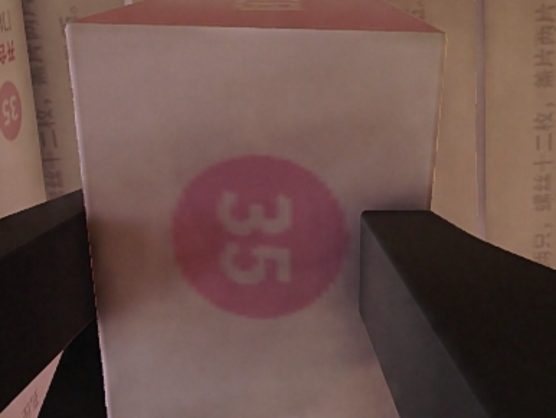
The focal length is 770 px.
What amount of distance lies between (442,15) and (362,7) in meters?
0.053

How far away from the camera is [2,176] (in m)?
0.121

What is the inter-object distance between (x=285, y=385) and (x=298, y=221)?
0.051 ft

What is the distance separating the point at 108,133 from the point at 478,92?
0.090 m

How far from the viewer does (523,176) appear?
0.135 meters

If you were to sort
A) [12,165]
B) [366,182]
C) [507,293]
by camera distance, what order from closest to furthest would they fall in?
1. [507,293]
2. [366,182]
3. [12,165]

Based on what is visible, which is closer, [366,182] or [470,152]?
[366,182]

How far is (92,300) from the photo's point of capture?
0.218ft

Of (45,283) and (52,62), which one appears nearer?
(45,283)

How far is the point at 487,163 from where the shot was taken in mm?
135

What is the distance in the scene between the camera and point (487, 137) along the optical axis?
0.437ft

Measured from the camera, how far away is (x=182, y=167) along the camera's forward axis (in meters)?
0.062

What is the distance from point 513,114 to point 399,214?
78mm

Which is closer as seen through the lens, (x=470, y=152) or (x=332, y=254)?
(x=332, y=254)

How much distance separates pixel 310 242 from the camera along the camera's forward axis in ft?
0.212

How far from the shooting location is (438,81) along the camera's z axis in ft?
0.195

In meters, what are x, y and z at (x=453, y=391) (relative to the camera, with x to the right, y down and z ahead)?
(0.008, 0.008, 0.033)

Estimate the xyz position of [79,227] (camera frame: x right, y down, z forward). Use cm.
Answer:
(-1.6, 0.1, 6.2)

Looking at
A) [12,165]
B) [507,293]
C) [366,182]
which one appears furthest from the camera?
[12,165]

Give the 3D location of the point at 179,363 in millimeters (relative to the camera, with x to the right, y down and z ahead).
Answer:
(-9, 13, 68)

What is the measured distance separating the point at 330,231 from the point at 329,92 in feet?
0.038

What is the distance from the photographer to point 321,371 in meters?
0.069
